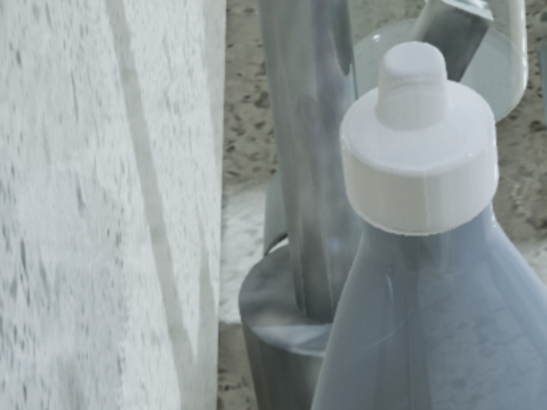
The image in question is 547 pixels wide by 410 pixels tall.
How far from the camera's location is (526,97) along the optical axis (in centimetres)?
91.2

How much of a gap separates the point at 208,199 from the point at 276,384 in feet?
0.53

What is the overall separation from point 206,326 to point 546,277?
0.13 m

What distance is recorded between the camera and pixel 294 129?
632mm

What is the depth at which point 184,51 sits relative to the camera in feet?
2.60

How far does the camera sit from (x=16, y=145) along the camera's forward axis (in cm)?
46.0

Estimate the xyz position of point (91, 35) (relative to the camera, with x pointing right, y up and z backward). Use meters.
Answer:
(-0.044, 0.041, -0.575)

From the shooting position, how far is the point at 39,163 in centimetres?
48.5

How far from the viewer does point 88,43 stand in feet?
1.87

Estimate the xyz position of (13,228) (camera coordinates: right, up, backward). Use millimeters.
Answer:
(-49, -4, -451)

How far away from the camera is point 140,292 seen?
63.0cm

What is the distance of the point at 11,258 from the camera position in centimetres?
44.5

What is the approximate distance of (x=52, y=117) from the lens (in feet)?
1.66

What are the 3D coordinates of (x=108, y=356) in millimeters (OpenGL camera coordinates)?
(-39, -36, -562)

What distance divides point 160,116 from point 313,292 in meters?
0.08
